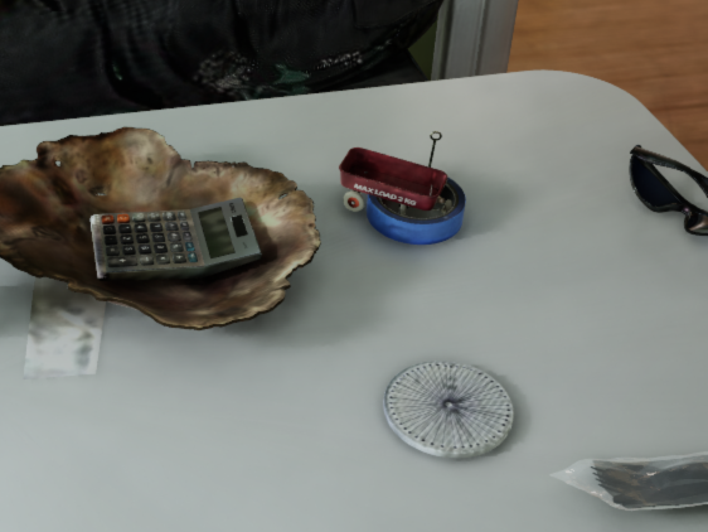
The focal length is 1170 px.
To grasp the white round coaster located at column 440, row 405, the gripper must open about 4.1 inches.
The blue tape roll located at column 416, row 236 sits 43.4 inches from the camera.
